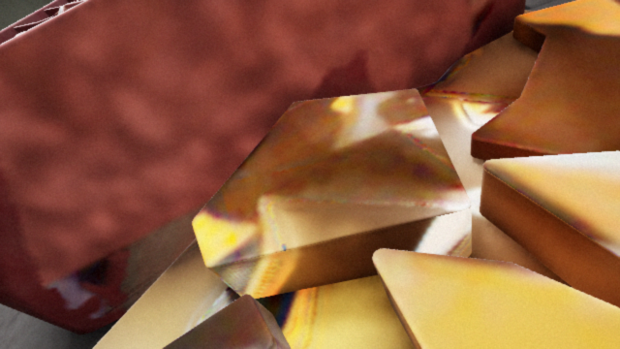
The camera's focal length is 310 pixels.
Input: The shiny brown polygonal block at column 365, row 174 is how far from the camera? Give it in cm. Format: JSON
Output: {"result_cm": 7.8}
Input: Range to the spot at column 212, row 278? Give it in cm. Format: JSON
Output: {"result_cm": 9.8}
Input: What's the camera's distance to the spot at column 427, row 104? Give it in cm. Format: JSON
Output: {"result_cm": 11.9}
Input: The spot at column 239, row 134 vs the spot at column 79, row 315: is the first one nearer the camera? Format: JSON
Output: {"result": true}
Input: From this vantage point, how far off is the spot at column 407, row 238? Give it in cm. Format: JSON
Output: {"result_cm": 6.9}
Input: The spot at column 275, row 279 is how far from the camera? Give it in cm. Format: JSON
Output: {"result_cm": 8.0}
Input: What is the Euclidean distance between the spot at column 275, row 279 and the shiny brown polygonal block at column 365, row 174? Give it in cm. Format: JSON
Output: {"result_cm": 3.5}
